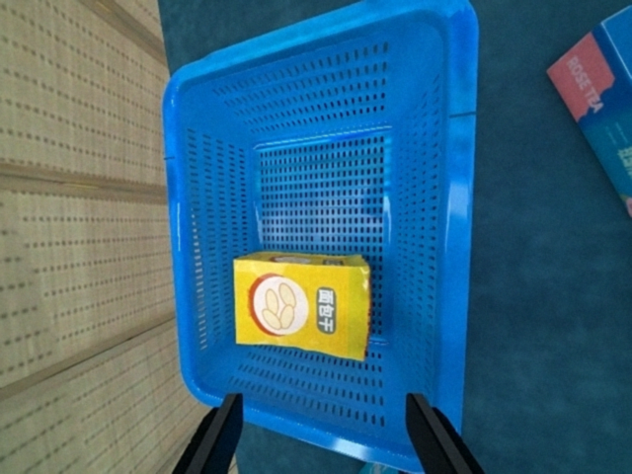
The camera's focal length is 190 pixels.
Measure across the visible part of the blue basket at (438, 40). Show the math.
True size ≈ 34.8 cm
Edges: (310, 443), (321, 14)
Apparent size = sqrt((321 - 310)^2 + (443 - 14)^2) = 429 px
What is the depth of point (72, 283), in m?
0.539
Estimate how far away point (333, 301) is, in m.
0.200
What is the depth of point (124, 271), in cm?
65.1
